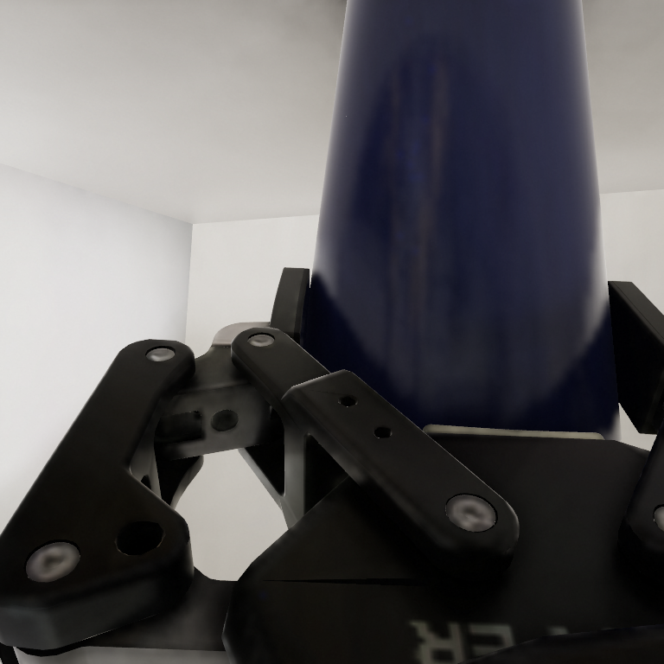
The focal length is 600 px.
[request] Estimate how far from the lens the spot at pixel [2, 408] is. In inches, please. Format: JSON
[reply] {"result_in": 14.3}
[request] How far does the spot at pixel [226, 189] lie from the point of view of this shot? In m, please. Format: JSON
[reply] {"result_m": 0.391}
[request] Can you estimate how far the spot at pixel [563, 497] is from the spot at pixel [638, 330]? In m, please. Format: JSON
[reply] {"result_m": 0.067}
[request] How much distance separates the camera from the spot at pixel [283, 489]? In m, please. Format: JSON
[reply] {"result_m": 0.113}
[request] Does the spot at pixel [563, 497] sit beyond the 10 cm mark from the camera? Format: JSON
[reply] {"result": false}
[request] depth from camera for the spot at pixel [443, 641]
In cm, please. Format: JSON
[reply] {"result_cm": 6.6}
